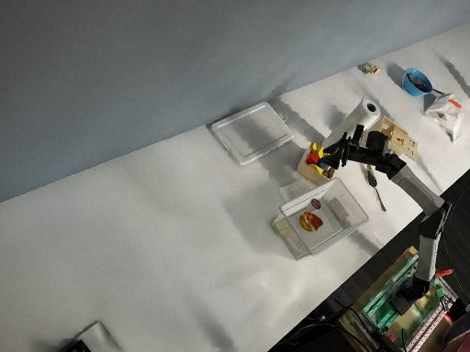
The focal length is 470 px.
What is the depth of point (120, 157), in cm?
151.9
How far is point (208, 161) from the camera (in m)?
1.667
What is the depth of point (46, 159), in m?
1.240
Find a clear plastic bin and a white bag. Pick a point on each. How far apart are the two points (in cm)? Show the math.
Clear plastic bin: pixel (349, 218), depth: about 174.4 cm
White bag: pixel (447, 114), depth: about 243.7 cm
Offset across the image: about 83.9 cm
Depth offset = 243.7 - 174.4 = 69.3 cm
Straight-line distance = sqrt(offset across the image^2 + depth offset^2) = sqrt(83.9^2 + 69.3^2) = 108.8 cm
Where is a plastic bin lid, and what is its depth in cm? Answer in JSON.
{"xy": [269, 129], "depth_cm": 187.5}
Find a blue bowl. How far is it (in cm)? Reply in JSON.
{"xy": [417, 92], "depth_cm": 245.4}
